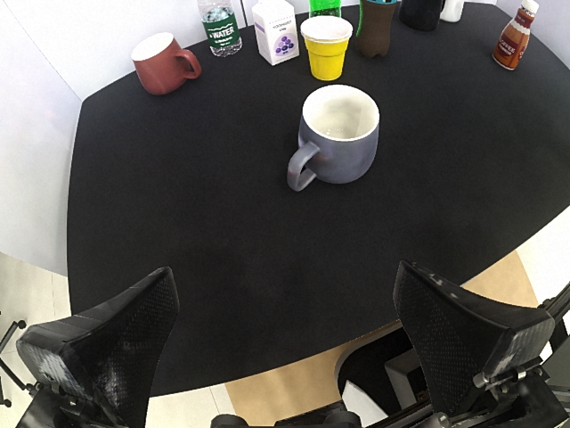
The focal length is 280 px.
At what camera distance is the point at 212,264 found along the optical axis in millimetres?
310

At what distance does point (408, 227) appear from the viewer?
30.4cm

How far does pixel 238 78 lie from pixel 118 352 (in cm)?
45.3

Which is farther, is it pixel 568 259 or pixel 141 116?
pixel 568 259

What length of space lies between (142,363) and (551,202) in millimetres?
508

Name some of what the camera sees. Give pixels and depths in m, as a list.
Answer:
- clear water bottle (216, 30): 0.404 m
- red brown cup (151, 67): 0.372 m
- white container (280, 33): 0.385 m
- blue gray cup (347, 142): 0.255 m
- yellow cup (332, 52): 0.350 m
- cola (373, 35): 0.377 m

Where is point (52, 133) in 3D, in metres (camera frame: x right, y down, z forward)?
(-0.422, -0.146, 0.371)

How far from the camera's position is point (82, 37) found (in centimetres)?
36.8

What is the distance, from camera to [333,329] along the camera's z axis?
27.0 cm

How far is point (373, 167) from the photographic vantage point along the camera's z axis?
0.340 metres

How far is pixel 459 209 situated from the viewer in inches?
12.02

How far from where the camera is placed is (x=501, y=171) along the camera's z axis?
31.9cm

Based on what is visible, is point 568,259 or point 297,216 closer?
point 297,216

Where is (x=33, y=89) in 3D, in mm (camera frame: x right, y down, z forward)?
(-447, -221, 320)

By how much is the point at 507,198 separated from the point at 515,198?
0.016m

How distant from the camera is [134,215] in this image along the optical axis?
0.347 m

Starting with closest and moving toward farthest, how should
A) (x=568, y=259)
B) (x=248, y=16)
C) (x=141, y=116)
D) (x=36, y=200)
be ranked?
1. (x=36, y=200)
2. (x=141, y=116)
3. (x=248, y=16)
4. (x=568, y=259)

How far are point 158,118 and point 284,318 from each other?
36.8 centimetres
